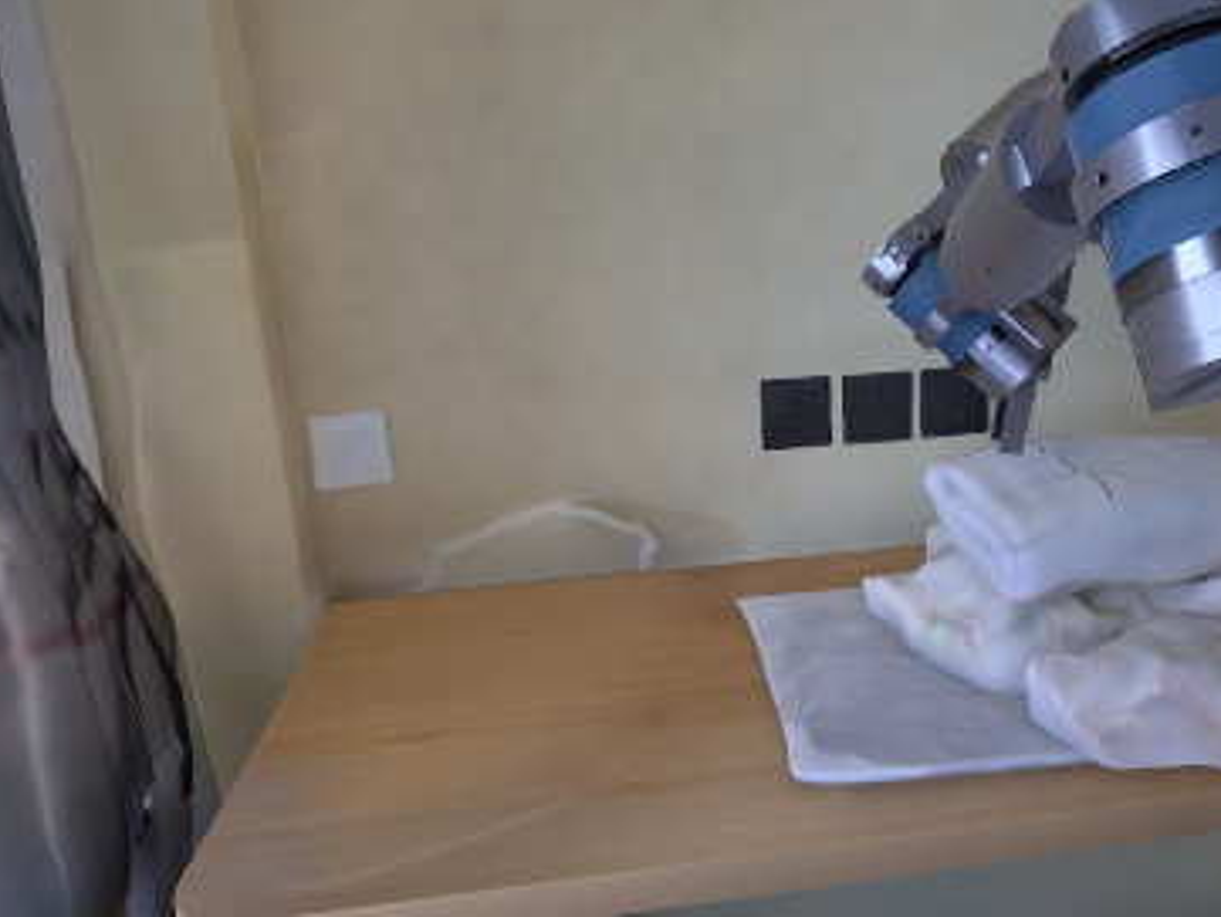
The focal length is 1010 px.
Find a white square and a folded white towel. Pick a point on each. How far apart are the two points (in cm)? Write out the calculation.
White square: pixel (333, 448), depth ≈ 117.7 cm
Folded white towel: pixel (1127, 502), depth ≈ 93.8 cm
Gap across the image ≈ 82.9 cm
Depth gap = 117.7 - 93.8 = 23.9 cm
Straight-line distance = √(gap across the image² + depth gap²) = √(82.9² + 23.9²) = 86.3 cm
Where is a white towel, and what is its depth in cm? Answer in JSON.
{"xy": [826, 691], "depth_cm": 94.8}
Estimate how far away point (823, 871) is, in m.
0.759
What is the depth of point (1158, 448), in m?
1.016
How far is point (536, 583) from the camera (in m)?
1.256
